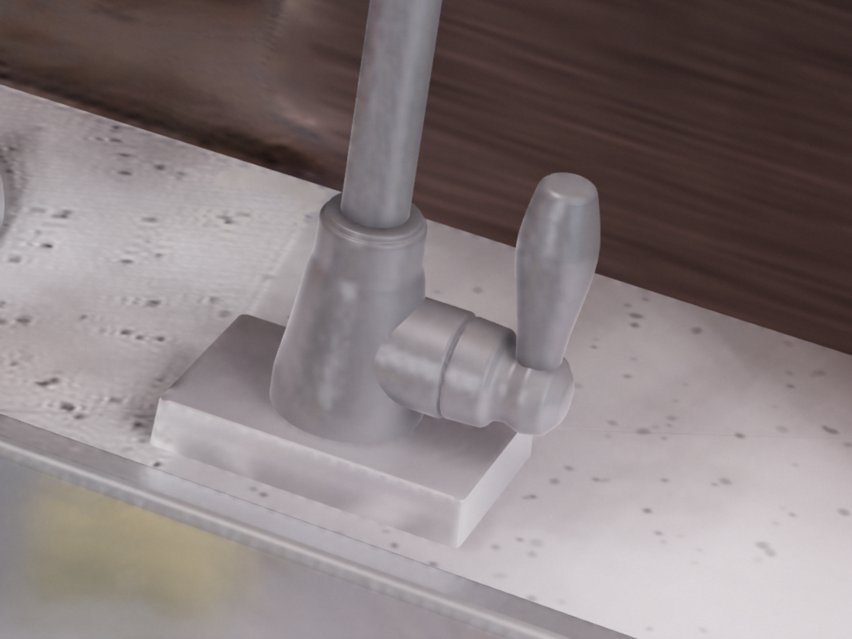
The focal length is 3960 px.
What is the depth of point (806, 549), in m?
1.087
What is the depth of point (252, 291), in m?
1.165
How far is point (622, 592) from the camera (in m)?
1.056
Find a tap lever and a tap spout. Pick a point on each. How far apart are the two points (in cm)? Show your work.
Tap lever: pixel (544, 247), depth ≈ 103.4 cm
Tap spout: pixel (380, 139), depth ≈ 104.1 cm
Offset in the image plane ≈ 5.2 cm
Depth offset = 104.1 - 103.4 = 0.7 cm
Straight-line distance = √(offset in the image plane² + depth offset²) = √(5.2² + 0.7²) = 5.2 cm
